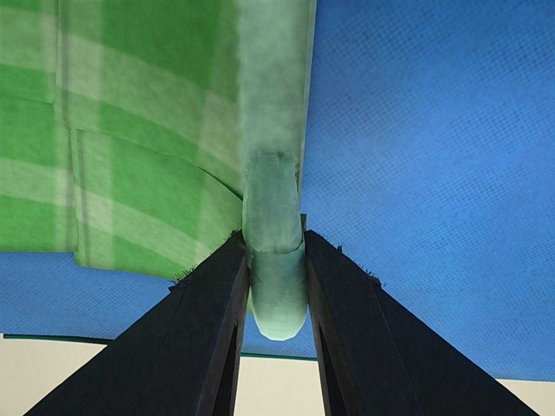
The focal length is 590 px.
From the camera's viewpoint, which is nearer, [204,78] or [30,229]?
[204,78]

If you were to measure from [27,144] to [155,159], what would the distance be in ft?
0.123

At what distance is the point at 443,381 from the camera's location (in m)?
0.087

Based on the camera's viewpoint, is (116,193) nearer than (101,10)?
No

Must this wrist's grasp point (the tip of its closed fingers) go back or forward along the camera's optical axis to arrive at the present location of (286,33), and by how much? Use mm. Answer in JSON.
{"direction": "back", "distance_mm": 23}

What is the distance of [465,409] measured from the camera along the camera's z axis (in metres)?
0.081

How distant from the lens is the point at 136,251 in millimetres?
177

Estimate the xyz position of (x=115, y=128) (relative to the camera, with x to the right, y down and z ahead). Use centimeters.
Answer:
(-4.1, -2.0, 15.0)

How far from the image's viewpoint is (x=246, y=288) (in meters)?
0.140

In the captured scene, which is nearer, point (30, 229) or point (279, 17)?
point (279, 17)

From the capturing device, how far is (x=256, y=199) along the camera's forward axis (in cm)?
13.2

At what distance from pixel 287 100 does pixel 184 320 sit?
0.182 ft

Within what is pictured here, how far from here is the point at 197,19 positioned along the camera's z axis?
12.8cm

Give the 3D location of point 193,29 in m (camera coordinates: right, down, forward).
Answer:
(-0.018, -0.039, 0.129)

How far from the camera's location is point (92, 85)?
144mm

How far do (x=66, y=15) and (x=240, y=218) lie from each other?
0.202ft

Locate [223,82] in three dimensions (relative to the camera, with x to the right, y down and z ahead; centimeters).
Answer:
(-1.2, -2.8, 13.3)

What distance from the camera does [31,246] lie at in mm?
185

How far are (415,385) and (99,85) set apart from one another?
0.102 metres

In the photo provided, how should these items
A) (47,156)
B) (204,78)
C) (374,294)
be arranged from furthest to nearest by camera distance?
(47,156) → (204,78) → (374,294)

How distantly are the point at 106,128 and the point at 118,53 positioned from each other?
2.2 cm

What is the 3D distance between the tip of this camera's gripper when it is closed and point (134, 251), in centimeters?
5.2

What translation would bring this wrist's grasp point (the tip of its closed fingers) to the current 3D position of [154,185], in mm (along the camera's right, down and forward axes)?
(-33, -14, 8)

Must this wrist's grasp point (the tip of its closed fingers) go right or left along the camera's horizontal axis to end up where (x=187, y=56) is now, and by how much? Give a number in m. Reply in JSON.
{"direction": "left", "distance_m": 0.020}

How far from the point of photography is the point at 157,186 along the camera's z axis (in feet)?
0.512

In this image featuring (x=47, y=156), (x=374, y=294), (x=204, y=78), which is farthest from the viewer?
(x=47, y=156)
